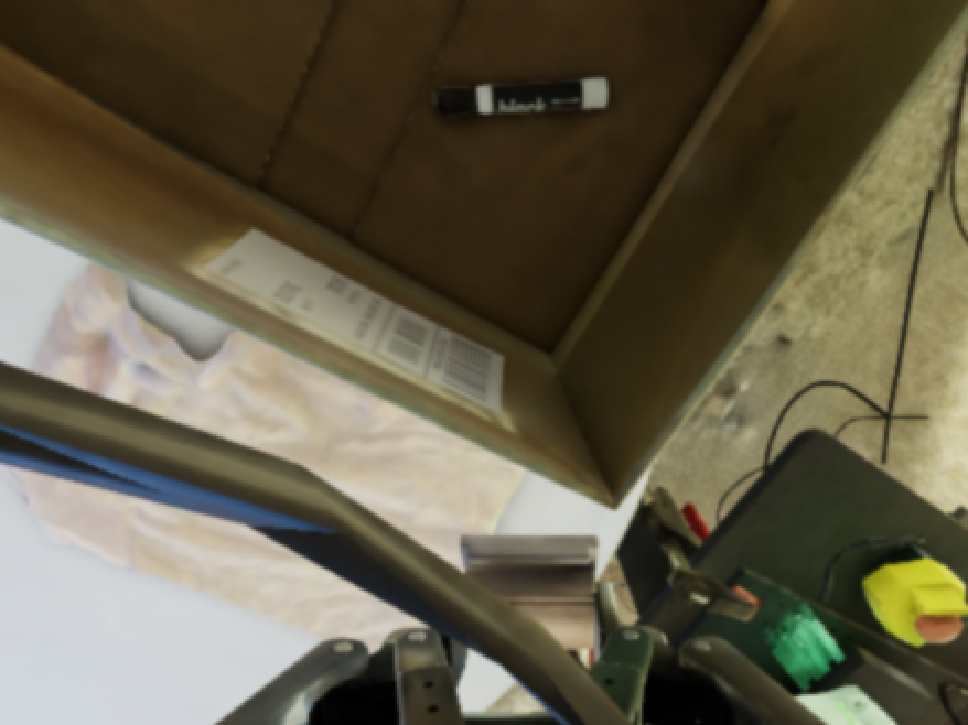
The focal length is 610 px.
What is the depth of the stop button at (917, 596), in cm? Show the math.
Actual span ≈ 8.1 cm
Edge pixels: (886, 628), (945, 568)
Span in the image = sqrt((945 - 886)^2 + (628 - 568)^2) = 84 px
Distance from the camera = focal length * actual span / span in the image = 610 * 8.1 / 84 = 58.8 cm
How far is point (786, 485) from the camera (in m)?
0.59
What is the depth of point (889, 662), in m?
0.69
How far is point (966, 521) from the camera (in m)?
1.51
